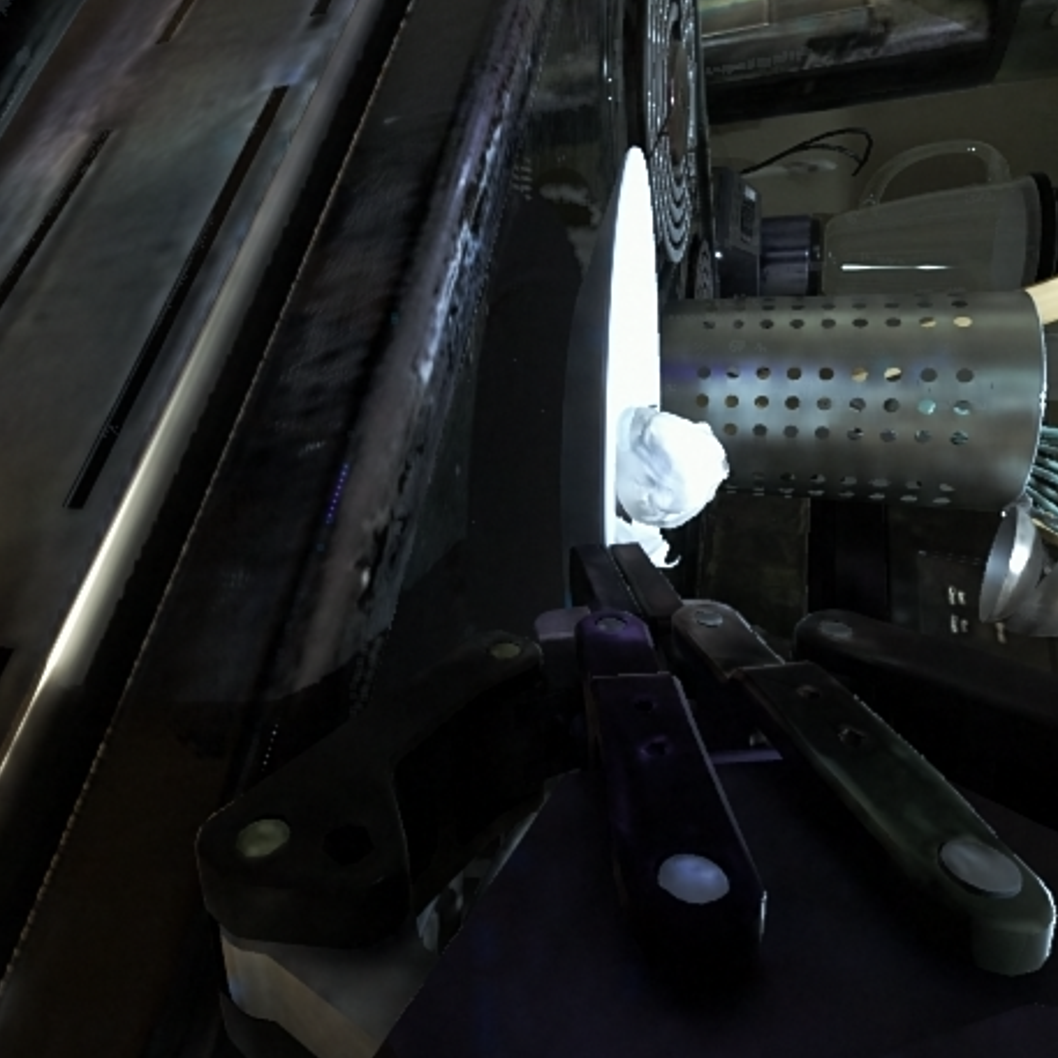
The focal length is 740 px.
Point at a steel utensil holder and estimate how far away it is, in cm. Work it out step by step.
Location: (825, 452)
Edge pixels: (929, 289), (929, 506)
Size in the image = 506 − 289 = 217 px
True size ≈ 11.5 cm
Depth = focal length × true size ÷ size in the image = 740 × 11.5 ÷ 217 = 39.2 cm
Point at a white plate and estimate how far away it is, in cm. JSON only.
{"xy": [626, 355], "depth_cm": 32.8}
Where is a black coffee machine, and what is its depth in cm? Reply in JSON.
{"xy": [827, 8], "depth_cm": 57.0}
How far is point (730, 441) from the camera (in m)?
0.408
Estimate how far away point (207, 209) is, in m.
0.182
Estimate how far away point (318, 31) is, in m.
0.209
